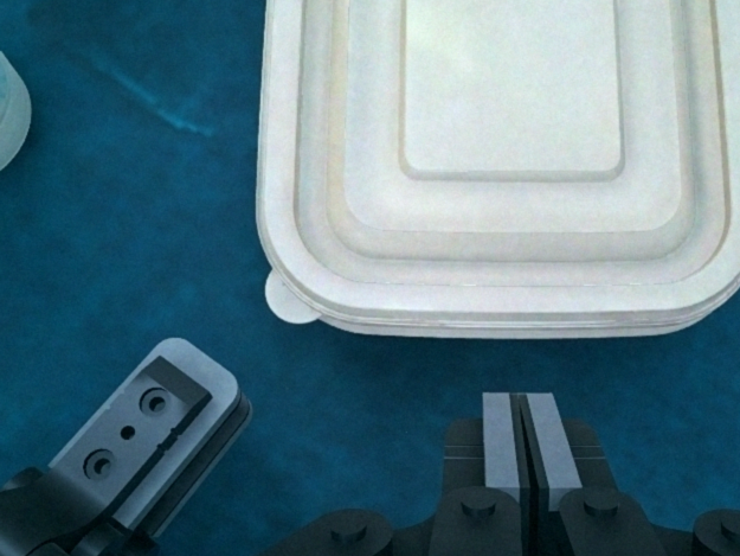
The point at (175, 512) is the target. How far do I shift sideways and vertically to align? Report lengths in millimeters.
left: 78 mm, down: 32 mm
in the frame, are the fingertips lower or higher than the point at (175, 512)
higher
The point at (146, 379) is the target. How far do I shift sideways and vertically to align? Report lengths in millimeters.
left: 78 mm, up: 6 mm
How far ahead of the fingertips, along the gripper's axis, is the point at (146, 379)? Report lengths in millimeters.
21 mm
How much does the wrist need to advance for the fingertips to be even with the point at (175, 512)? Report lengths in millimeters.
30 mm
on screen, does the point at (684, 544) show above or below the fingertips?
below
